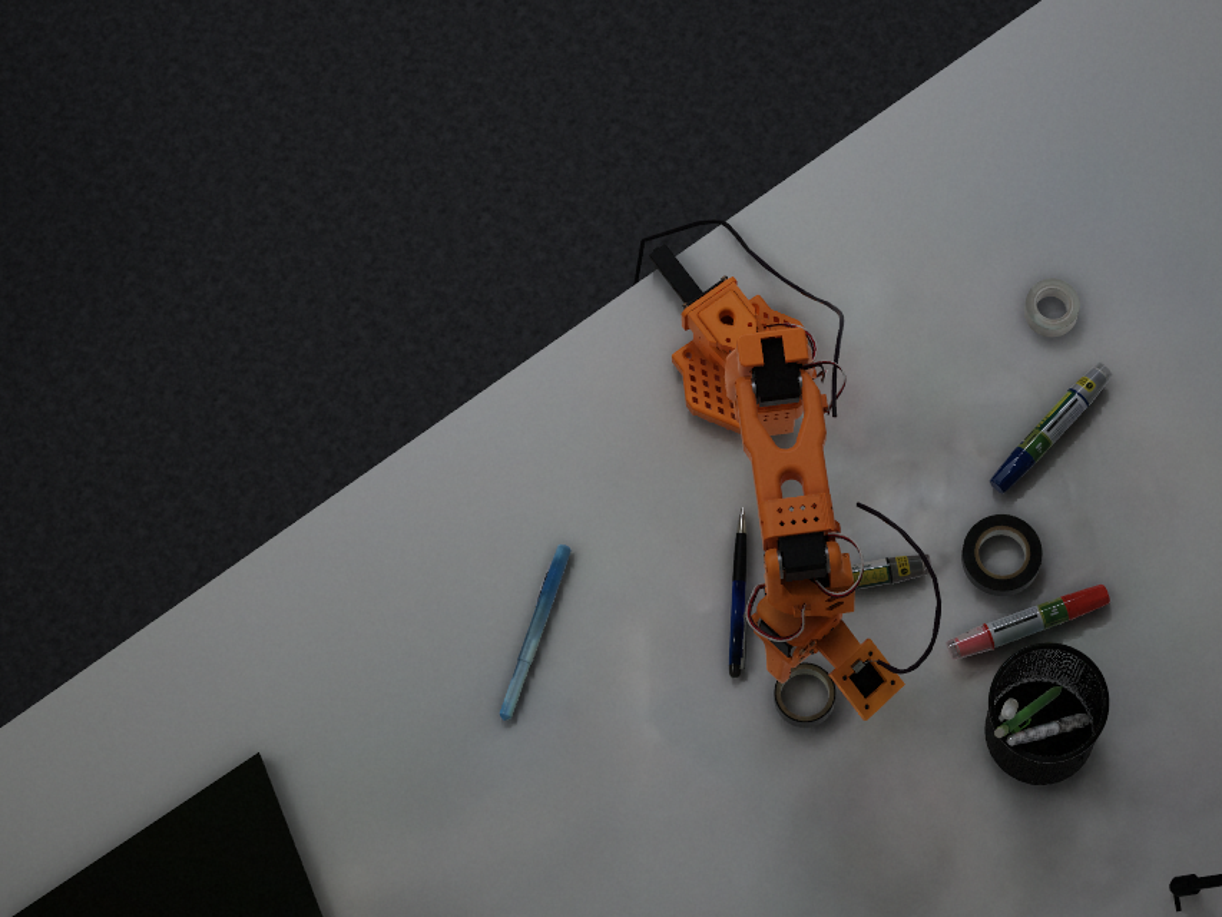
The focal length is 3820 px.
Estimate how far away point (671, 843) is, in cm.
290.0
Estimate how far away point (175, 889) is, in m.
2.872
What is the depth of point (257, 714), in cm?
292.8
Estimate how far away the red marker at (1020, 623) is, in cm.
295.5
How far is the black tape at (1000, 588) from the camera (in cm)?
301.8
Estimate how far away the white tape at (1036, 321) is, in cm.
304.3
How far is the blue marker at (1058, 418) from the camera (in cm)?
308.2
